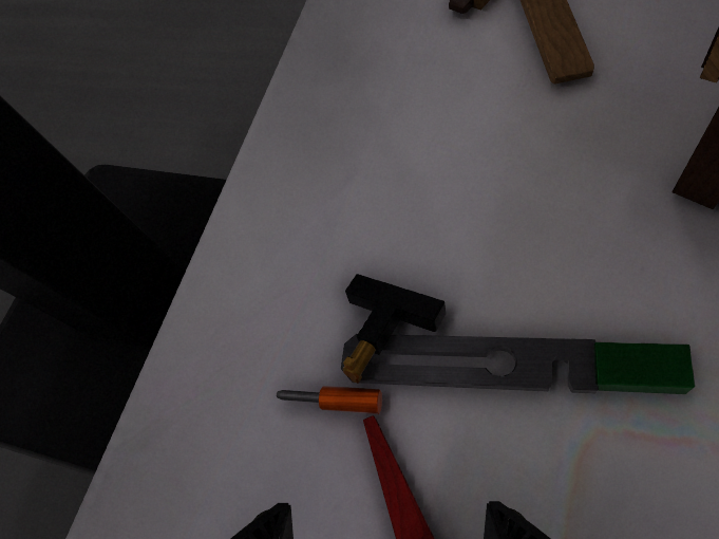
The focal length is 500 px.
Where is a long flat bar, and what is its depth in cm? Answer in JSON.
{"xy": [599, 360], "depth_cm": 20.0}
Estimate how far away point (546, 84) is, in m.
0.273
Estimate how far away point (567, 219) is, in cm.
23.9
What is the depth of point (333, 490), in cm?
20.9
